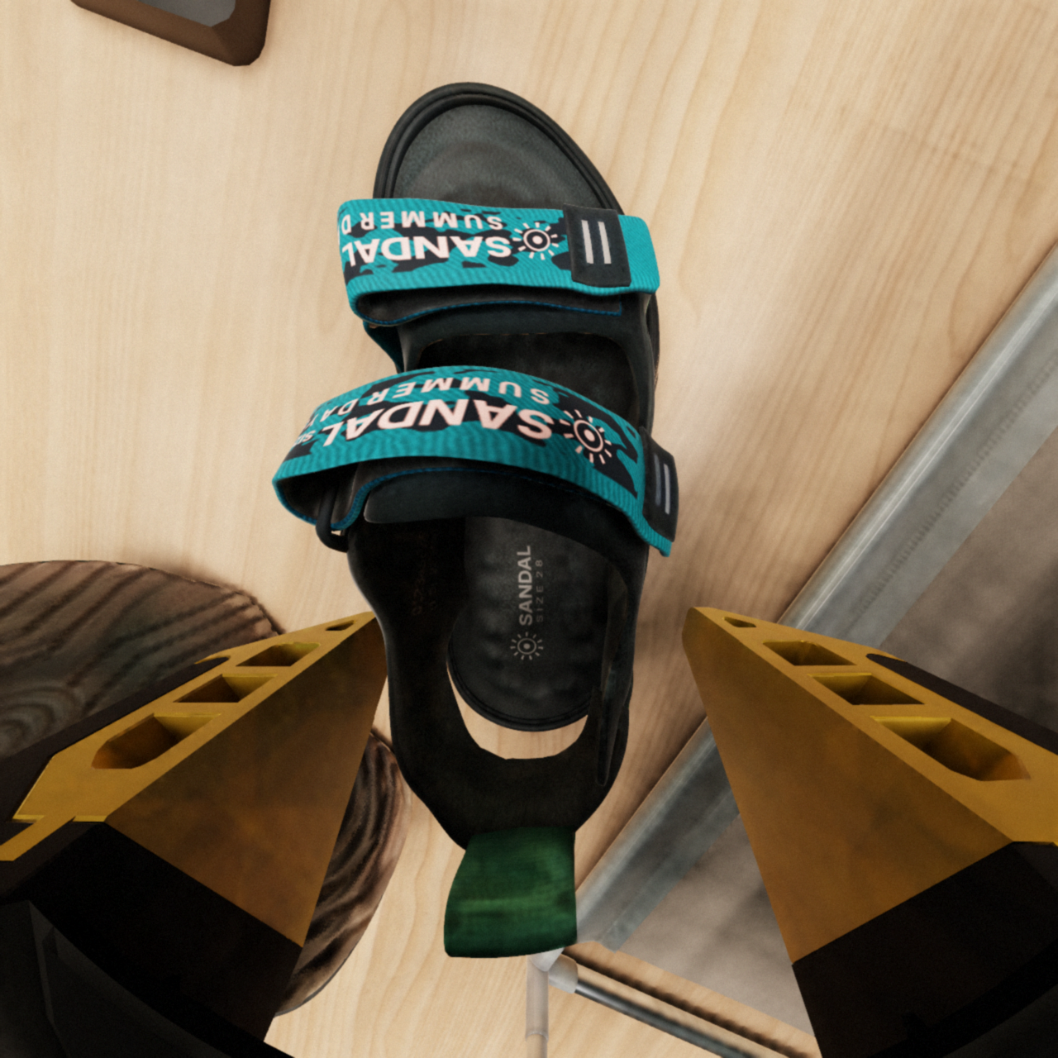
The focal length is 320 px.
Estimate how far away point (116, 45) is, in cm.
10.7
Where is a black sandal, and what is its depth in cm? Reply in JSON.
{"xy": [502, 531], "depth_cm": 10.9}
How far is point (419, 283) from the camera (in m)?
0.06
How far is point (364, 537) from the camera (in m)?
0.06
